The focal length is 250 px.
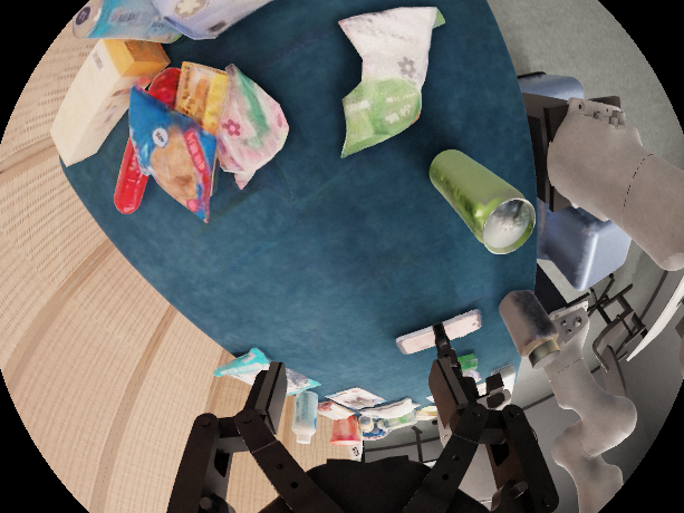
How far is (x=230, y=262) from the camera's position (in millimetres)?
375

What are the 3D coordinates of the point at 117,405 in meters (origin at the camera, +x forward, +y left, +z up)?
(0.584, 0.912, -0.604)

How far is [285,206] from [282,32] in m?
0.220

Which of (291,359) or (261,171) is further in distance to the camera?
(291,359)

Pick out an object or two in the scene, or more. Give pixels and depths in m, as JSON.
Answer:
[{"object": "blue can", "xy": [171, 34], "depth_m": 0.152}, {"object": "green can", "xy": [473, 182], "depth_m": 0.188}, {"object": "white green snack bag", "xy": [382, 110], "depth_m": 0.203}]

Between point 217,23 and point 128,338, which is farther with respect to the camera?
point 128,338

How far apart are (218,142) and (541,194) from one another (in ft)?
1.540

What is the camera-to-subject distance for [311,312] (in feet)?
1.453

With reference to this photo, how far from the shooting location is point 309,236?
34.6cm

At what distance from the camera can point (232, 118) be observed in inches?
8.51

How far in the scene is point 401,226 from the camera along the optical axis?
1.099ft

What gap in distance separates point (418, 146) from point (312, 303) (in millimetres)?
303

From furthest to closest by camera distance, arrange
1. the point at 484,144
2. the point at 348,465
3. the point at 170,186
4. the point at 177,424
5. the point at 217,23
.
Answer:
the point at 177,424
the point at 484,144
the point at 170,186
the point at 217,23
the point at 348,465

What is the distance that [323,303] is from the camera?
42.8 cm

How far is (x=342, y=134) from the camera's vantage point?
26.2cm

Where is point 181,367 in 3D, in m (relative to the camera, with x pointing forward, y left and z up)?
(1.022, 0.839, -0.578)

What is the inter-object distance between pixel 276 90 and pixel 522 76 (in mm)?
930

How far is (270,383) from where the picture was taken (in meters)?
0.109
